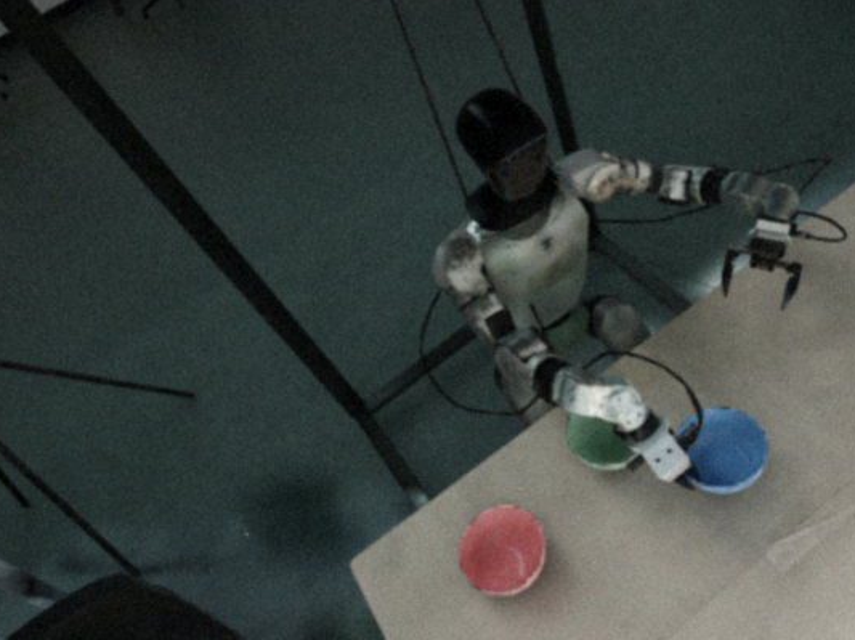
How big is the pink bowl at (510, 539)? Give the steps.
Actual span ~ 12.8 cm
Edges: (502, 505), (502, 594)
Span in pixels = 594 - 505 = 89 px
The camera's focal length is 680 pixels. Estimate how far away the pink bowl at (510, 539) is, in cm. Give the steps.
Depth = focal length * actual span / span in pixels = 680 * 12.8 / 89 = 97.8 cm
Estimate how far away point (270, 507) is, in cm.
219.6
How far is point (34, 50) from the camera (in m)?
1.221
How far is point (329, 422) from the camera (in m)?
2.346
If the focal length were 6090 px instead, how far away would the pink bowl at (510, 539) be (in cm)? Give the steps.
Depth = focal length * actual span / span in pixels = 6090 * 12.8 / 89 = 875.9 cm
